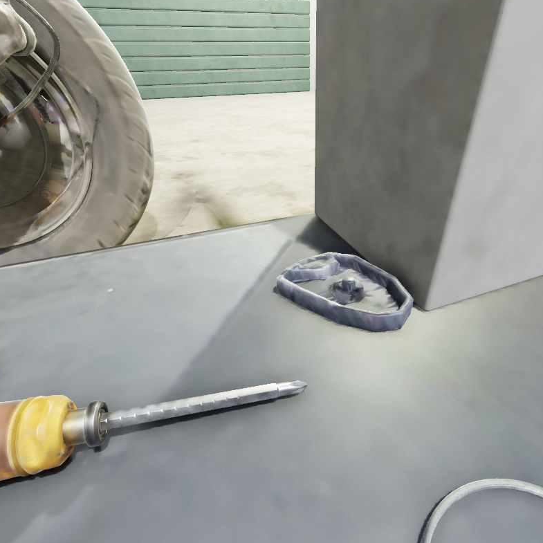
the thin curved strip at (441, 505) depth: 3.7 inches
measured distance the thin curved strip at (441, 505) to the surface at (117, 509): 4.0 inches
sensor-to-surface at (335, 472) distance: 4.3 inches
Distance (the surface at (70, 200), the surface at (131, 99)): 6.4 inches
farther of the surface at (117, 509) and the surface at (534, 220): the surface at (534, 220)
